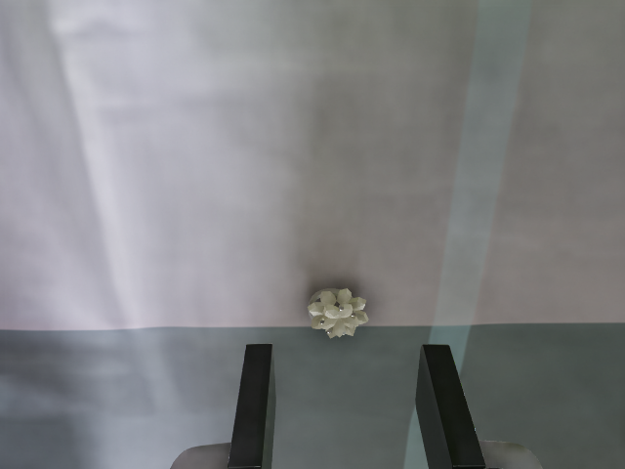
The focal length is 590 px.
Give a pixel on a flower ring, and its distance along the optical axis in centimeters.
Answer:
(339, 324), 19.9 centimeters

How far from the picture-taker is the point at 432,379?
136 mm

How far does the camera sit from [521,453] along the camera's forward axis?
0.401ft

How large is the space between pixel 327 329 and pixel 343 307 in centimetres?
1.1

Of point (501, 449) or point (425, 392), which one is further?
point (425, 392)

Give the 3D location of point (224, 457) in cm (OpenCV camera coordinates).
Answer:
(-1.8, 4.6, 12.2)

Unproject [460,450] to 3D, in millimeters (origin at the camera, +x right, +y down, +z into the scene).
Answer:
(30, 44, 119)

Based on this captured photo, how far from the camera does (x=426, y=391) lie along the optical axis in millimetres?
143

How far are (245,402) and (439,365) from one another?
4.7 centimetres

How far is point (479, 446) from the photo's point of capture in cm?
12.0

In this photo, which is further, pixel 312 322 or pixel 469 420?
pixel 312 322

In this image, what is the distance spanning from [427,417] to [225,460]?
0.050 meters

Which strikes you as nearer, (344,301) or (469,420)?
(469,420)

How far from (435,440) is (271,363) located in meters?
0.042

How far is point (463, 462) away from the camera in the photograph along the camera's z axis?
11.7cm

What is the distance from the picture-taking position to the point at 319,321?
20.0 cm

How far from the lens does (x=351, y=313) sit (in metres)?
0.196

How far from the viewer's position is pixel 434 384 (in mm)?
135
